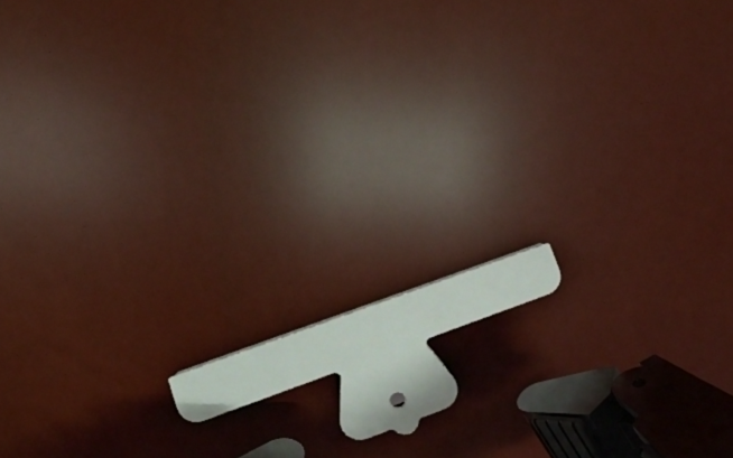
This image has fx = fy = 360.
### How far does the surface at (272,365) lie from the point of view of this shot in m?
around 0.129 m

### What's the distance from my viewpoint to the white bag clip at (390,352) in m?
around 0.128 m

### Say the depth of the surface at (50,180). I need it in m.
around 0.129 m

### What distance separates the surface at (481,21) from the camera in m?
around 0.134 m

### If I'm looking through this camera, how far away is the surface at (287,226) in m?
around 0.135 m

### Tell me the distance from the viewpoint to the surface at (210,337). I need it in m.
around 0.136 m

